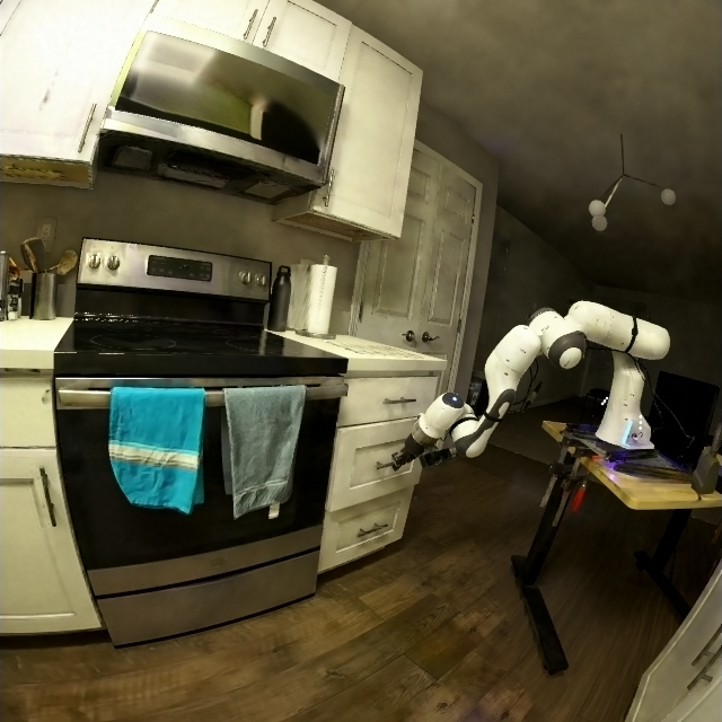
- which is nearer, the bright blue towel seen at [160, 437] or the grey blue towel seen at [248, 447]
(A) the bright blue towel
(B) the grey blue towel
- A
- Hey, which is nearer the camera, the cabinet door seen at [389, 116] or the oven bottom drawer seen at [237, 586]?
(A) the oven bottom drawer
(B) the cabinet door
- A
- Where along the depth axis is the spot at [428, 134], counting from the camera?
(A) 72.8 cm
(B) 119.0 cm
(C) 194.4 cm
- C
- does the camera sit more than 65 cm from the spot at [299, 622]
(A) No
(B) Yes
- B
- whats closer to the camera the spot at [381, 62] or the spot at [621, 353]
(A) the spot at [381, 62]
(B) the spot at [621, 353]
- B
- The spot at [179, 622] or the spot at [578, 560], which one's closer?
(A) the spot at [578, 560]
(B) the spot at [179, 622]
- B
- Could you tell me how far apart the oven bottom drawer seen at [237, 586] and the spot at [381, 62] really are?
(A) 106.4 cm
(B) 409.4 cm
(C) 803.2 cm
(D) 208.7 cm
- D
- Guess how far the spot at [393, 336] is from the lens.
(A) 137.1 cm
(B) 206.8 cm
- B
